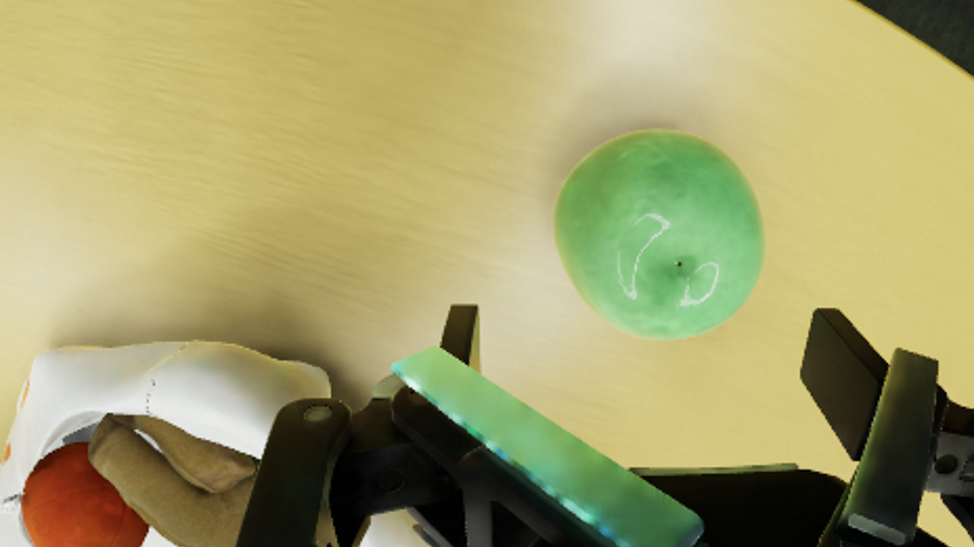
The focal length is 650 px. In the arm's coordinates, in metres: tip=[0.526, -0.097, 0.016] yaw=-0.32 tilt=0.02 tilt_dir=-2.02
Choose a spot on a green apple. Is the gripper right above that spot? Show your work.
Green apple: pixel (685, 229)
Going straight down, the gripper lands at: (619, 249)
Gap right in the image: about 0.022 m
Gap up in the image: about 0.008 m
Image right, in the arm's axes = (cos(yaw), sin(yaw)) = (cos(-0.32), sin(-0.32)) = (0.949, -0.315)
Image up, in the arm's axes = (-sin(yaw), cos(yaw)) = (0.315, 0.949)
Move = gap right * image right + gap up * image up = 0.022 * (0.949, -0.315) + 0.008 * (0.315, 0.949) = (0.023, 0.001) m
New position = tip + move = (0.526, -0.097) + (0.023, 0.001) = (0.549, -0.096) m
Distance to move = sqrt(0.023^2 + 0.001^2) = 0.023 m
Lined up (within 0.02 m)? 0.023 >= 0.02, so no
